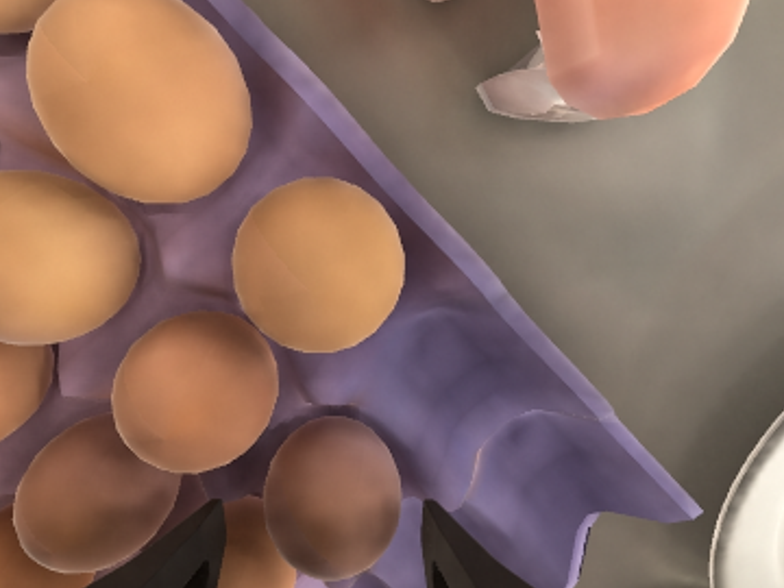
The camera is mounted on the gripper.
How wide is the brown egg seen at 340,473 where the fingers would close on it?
3.8 cm
